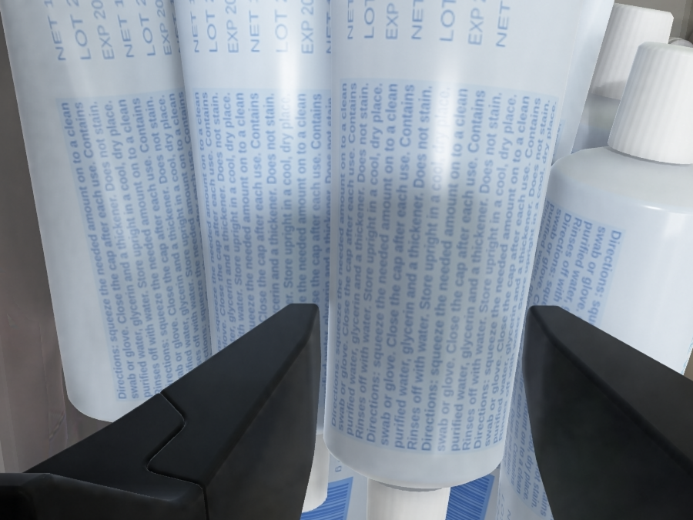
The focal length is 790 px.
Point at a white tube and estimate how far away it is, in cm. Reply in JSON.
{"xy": [400, 74], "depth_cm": 13.7}
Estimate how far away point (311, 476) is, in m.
0.183
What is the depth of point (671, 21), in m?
0.176
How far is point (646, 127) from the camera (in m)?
0.146
